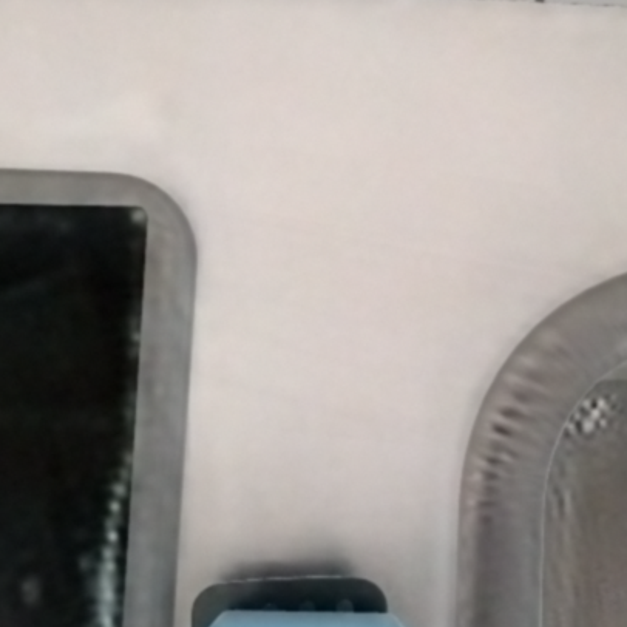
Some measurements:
Relative to the camera, the spot at <516, 252> sits at a depth of 17cm.
The z-distance from the camera to the spot at <201, 385> is 17cm.
The spot at <515, 623> has a depth from the camera of 15cm.
Of the spot at <593, 410> and the spot at <519, 519>, the one nearer the lens is the spot at <519, 519>.
